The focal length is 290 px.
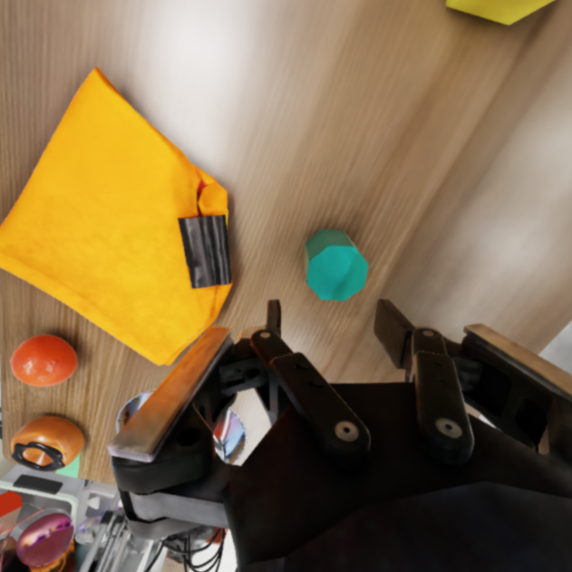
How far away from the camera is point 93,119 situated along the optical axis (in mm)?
162

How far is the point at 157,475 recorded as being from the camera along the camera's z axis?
2.62 inches

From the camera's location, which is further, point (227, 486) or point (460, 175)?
point (460, 175)

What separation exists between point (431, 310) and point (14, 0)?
1.083 feet

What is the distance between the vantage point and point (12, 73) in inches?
6.75

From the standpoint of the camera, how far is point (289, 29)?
16.3 centimetres

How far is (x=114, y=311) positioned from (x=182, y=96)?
0.512ft

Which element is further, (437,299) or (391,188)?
(437,299)

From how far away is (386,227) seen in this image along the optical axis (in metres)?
0.211

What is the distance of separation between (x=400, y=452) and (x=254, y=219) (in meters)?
0.171

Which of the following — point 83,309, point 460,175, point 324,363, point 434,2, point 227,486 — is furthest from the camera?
point 324,363

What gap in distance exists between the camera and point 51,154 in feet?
0.559

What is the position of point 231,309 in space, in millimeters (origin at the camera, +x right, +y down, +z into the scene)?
(-45, 19, 240)

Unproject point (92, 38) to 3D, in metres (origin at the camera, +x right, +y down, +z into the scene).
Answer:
(-0.109, -0.140, 0.165)

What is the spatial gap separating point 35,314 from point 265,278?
0.195m

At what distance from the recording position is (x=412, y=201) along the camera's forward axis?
203mm

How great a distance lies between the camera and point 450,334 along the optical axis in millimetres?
251

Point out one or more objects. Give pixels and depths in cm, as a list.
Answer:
- cable basket [204, 534]: 119.6 cm
- green octagonal block [336, 269]: 18.1 cm
- orange folded cloth [104, 165]: 17.3 cm
